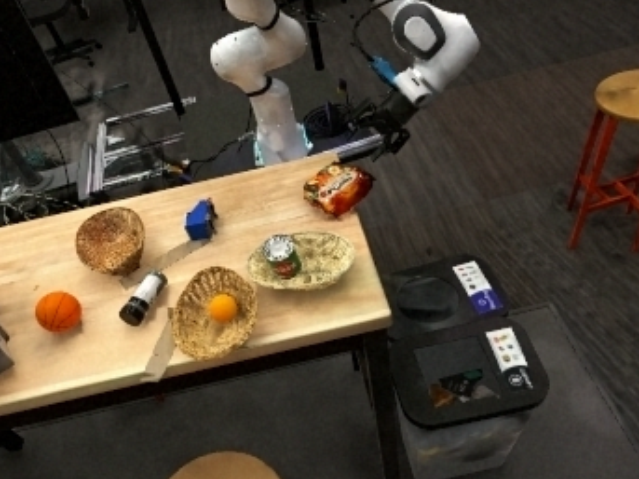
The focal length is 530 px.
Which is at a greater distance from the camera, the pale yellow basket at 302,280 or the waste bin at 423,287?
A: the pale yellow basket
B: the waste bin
B
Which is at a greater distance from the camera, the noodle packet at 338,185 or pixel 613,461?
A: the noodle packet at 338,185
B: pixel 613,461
B
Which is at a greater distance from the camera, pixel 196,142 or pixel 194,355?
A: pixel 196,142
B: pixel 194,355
A
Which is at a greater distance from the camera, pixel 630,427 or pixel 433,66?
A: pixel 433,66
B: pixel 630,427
B
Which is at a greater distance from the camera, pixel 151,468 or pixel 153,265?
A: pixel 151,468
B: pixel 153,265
A
